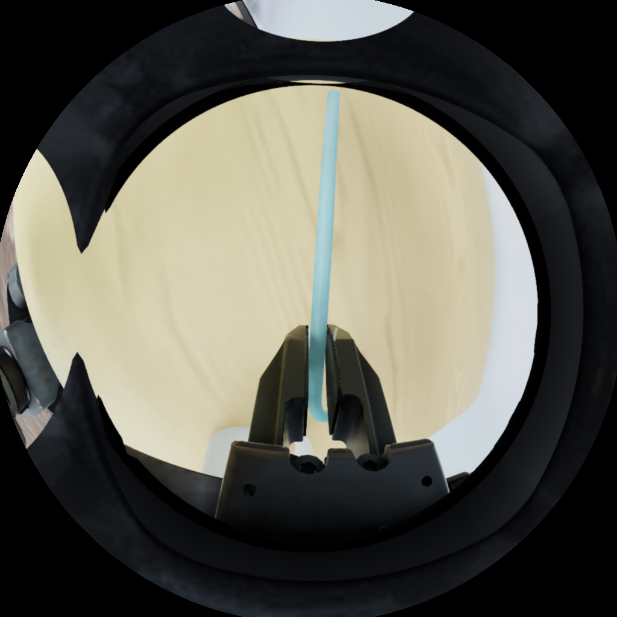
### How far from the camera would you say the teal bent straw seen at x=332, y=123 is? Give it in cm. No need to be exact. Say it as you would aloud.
eight centimetres

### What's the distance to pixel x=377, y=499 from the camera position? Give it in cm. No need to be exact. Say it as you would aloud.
two centimetres

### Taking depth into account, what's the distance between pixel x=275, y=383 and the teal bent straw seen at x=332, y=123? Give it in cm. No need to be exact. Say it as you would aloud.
twelve centimetres

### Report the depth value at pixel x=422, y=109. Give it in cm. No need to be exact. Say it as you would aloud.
one centimetre

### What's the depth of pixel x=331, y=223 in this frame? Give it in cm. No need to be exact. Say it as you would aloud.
nine centimetres

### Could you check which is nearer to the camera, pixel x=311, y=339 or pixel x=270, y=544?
pixel x=270, y=544

